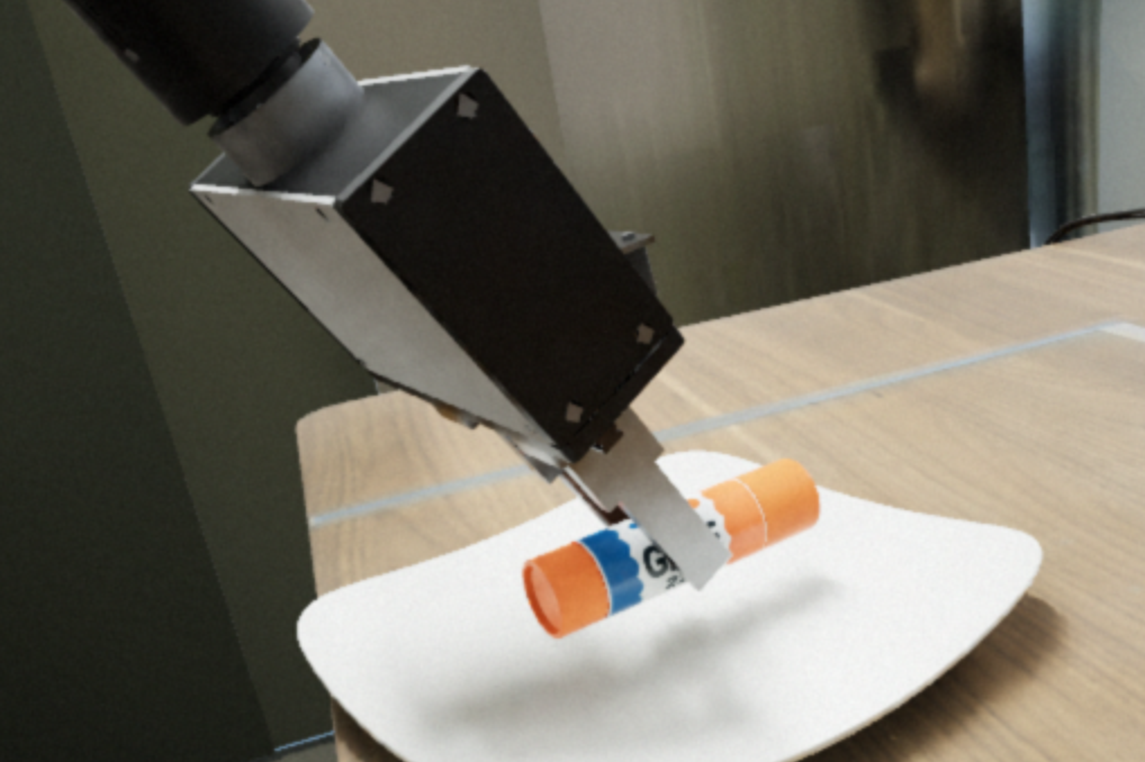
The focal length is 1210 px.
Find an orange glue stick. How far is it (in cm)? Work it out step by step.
Pixel: (588, 581)
Opposite edges: (584, 537), (616, 613)
Size in the image = sqrt((616 - 584)^2 + (613 - 537)^2) = 82 px
True size ≈ 2.6 cm
Depth = focal length * true size / size in the image = 1210 * 2.6 / 82 = 38.4 cm
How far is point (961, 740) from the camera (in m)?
0.350
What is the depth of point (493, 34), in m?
1.770
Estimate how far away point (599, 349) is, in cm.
29.2
